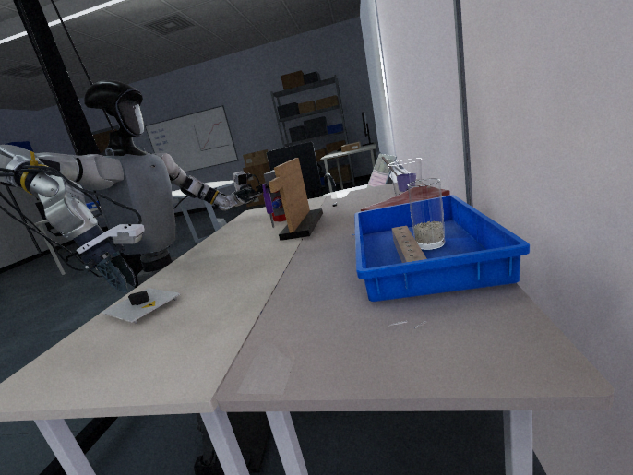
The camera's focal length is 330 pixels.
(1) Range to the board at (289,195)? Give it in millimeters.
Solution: 932
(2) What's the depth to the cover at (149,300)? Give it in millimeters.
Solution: 674
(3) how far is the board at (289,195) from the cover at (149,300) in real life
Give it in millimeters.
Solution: 451
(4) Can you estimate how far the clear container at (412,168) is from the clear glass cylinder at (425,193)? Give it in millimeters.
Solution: 466
